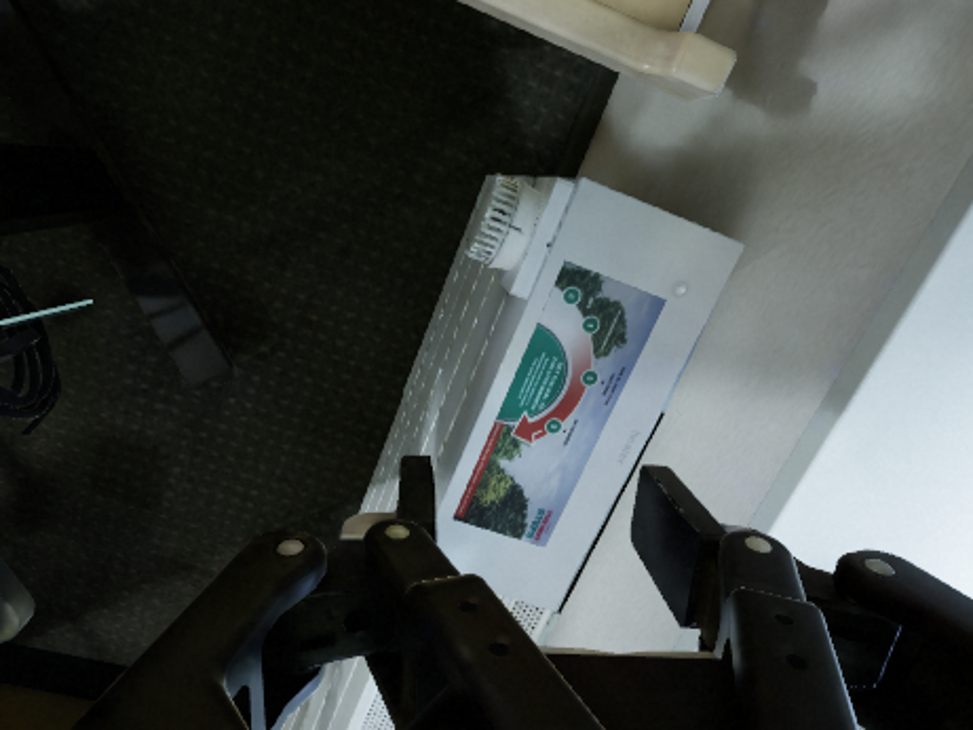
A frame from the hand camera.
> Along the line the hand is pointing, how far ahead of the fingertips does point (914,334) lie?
~12.5 centimetres
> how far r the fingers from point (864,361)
~21.2 centimetres
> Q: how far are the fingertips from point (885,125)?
~32.0 centimetres
